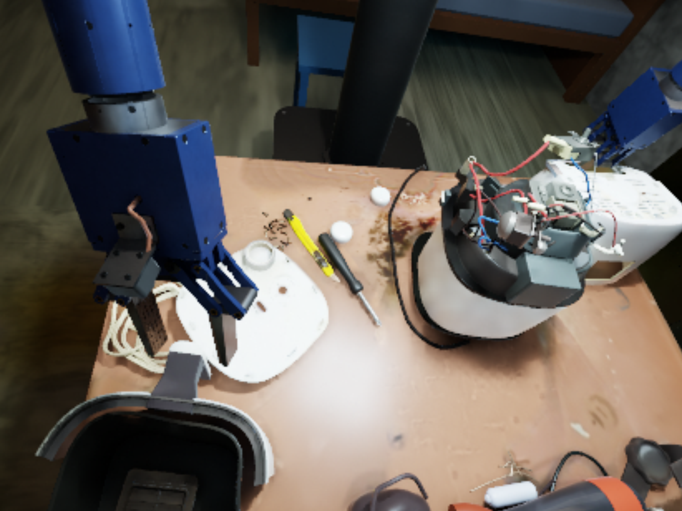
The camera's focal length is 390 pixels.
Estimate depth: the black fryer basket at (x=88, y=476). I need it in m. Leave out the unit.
0.400
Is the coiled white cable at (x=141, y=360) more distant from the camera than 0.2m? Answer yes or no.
Yes
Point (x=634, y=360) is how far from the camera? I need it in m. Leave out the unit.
0.638
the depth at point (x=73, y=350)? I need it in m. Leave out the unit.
1.124
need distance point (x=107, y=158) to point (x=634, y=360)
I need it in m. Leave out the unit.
0.781
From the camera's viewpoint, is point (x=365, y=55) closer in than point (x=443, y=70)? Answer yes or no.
Yes
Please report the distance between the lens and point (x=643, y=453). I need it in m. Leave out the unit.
0.541
